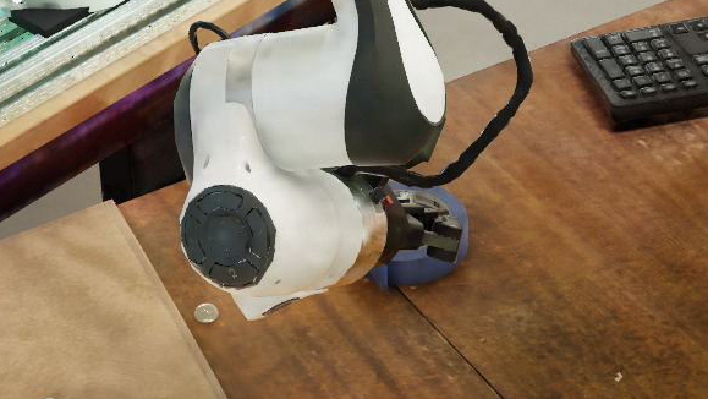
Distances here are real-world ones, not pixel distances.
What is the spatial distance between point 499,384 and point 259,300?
248 mm

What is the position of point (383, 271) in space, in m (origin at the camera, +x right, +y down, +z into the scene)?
(0.024, 0.058, 1.992)

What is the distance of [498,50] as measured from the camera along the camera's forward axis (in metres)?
3.659

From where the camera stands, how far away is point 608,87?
86.22 inches

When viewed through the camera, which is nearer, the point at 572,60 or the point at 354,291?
the point at 354,291

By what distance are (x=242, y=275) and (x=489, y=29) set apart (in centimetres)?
213.6

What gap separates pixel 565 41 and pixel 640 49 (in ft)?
0.264

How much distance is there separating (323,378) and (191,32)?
312 mm

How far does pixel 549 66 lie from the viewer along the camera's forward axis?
225.3cm

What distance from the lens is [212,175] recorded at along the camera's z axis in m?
1.611

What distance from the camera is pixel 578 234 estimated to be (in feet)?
6.750

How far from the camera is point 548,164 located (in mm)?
2135

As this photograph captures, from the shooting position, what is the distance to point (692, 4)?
7.639 ft

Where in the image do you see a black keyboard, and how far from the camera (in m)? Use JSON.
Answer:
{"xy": [637, 72], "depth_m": 2.204}

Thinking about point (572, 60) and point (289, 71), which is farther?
point (572, 60)

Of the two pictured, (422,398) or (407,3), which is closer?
(407,3)

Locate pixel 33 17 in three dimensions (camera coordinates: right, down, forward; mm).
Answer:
(-279, -158, 2124)

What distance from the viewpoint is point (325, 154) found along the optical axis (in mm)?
1631
